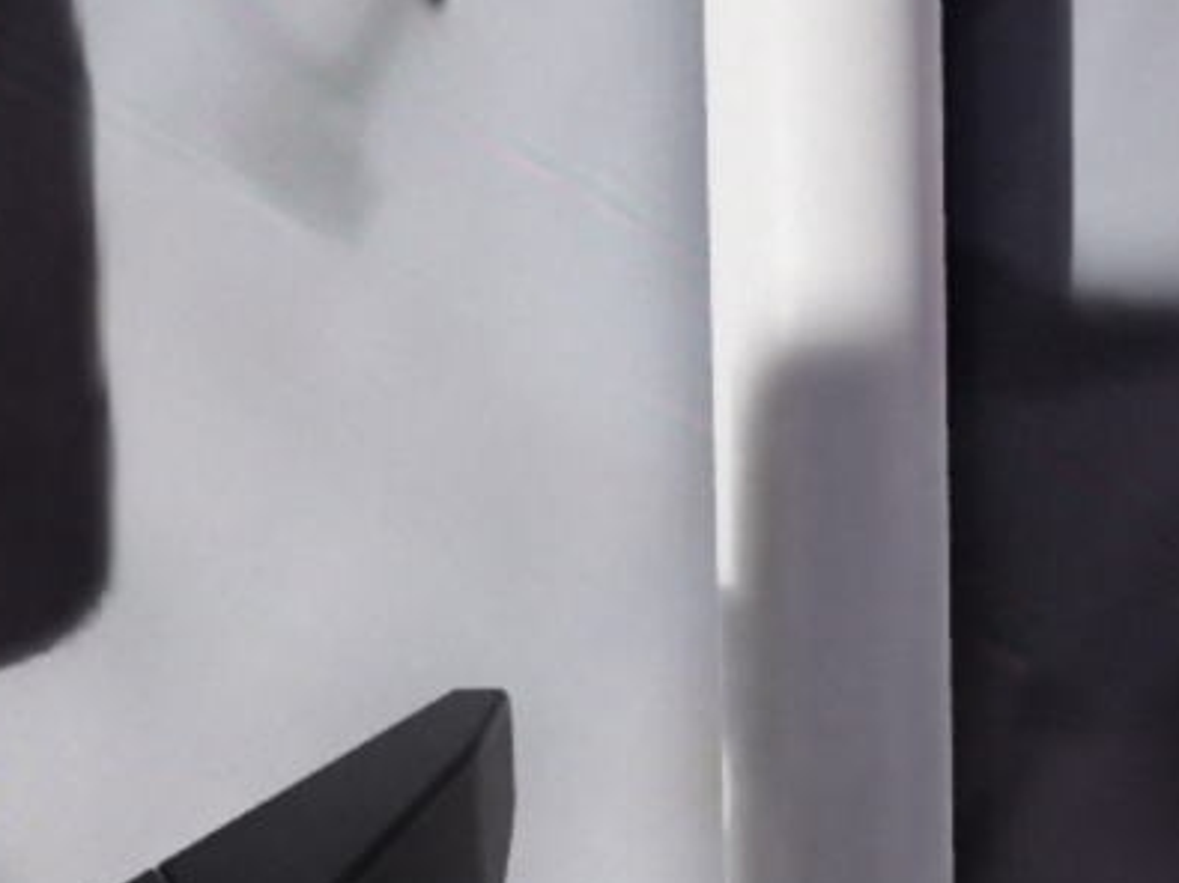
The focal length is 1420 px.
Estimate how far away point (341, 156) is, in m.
0.132
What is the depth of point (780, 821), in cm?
11.6
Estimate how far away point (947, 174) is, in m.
0.132
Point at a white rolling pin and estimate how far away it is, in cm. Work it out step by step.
Pixel: (786, 90)
Edges: (711, 305), (946, 302)
Span in pixels = sqrt((946 - 711)**2 + (305 - 302)**2) = 235 px
Actual span ~ 2.0 cm
Depth = focal length * actual span / span in pixels = 1420 * 2.0 / 235 = 12.1 cm
